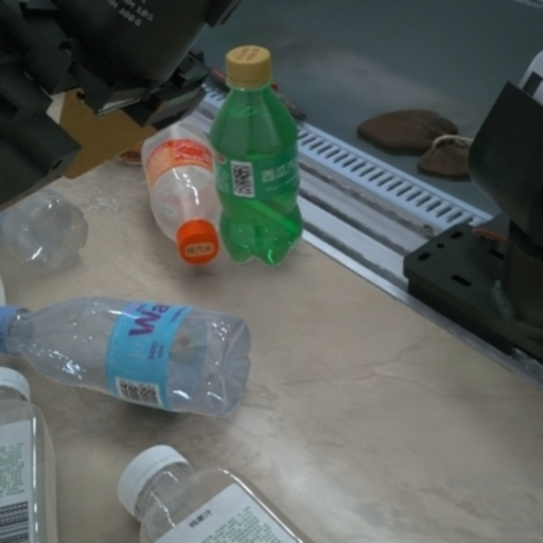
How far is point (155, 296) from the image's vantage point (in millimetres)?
600

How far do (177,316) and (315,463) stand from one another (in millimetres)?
118

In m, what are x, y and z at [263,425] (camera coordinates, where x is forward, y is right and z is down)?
(0.497, -0.005, 0.094)

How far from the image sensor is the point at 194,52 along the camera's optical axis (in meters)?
0.91

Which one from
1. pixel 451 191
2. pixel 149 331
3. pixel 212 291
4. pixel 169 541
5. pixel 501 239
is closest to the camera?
pixel 169 541

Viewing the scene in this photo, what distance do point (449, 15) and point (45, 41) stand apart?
78.0cm

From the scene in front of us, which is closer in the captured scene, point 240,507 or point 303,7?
point 240,507

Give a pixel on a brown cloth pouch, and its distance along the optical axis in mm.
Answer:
(420, 136), 738 mm

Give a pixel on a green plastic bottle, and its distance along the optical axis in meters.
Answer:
(258, 151), 0.549 meters

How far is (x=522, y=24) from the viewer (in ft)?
3.15

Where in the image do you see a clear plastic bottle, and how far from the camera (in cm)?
(99, 335), 48.6 cm

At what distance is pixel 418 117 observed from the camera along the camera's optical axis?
762mm

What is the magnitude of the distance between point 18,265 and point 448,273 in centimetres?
32.8

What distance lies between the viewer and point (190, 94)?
0.39 m

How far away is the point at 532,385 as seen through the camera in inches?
20.14

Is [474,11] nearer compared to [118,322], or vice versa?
[118,322]

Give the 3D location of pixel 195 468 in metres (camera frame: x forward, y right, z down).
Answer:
(0.475, -0.044, 0.114)

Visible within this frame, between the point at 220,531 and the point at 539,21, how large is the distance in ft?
2.58

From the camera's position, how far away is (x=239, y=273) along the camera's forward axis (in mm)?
617

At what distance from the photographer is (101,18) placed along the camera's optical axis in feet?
1.06
